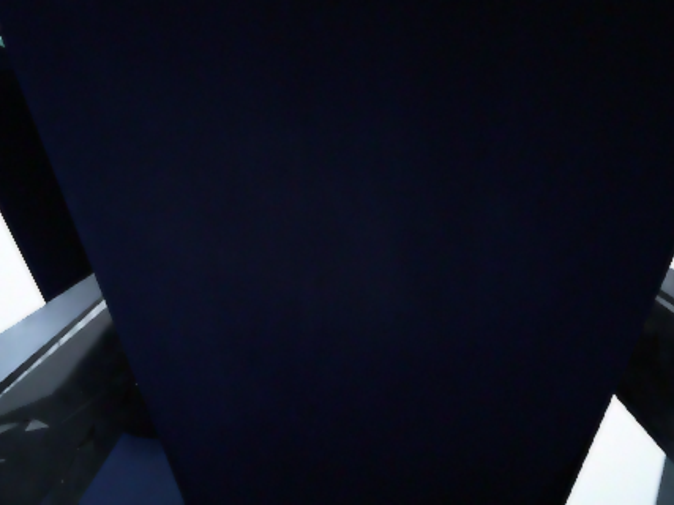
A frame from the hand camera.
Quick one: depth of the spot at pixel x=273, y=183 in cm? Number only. 2.2
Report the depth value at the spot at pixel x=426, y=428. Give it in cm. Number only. 3.2
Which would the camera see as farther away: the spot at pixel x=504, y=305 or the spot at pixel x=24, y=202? spot at pixel x=24, y=202
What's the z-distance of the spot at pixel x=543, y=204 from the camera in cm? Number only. 2.3
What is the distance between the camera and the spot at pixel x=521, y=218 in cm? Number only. 2.3
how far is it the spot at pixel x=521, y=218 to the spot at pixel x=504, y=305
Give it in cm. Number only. 0.6
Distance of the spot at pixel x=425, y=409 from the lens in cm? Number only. 3.1
